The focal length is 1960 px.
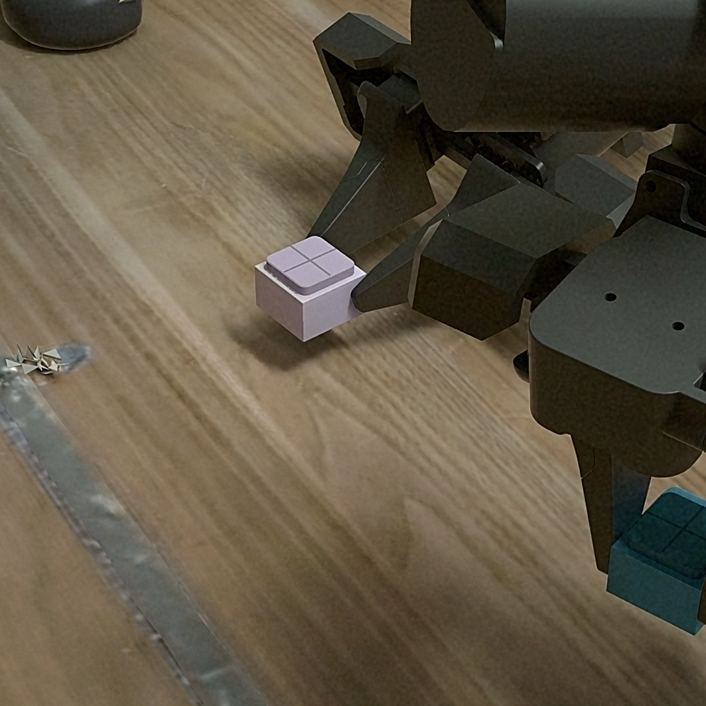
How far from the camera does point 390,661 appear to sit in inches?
25.85

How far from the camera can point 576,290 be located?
0.507 m

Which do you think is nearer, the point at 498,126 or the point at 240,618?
the point at 498,126

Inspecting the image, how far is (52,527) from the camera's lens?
0.709 m

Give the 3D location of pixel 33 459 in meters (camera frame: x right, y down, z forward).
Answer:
(-0.120, 0.040, 0.739)

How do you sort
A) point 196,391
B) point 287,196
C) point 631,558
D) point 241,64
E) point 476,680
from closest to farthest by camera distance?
1. point 631,558
2. point 476,680
3. point 196,391
4. point 287,196
5. point 241,64

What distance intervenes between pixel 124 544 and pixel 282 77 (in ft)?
1.111

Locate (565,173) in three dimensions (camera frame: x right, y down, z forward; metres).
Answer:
(0.081, -0.068, 0.744)

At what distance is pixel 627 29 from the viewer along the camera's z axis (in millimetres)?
467

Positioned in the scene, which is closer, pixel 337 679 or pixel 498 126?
pixel 498 126

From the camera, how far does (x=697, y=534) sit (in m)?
0.597

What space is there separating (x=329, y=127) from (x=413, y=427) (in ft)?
0.738

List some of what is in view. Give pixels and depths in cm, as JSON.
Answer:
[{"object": "blue toy building block", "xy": [668, 576], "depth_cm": 59.0}, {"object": "purple toy building block", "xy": [317, 274], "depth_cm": 76.3}]

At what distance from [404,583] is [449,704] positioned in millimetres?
58

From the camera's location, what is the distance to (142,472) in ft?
2.405

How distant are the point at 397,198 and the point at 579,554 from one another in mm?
191

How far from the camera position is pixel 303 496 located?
2.371 feet

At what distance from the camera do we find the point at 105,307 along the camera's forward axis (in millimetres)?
816
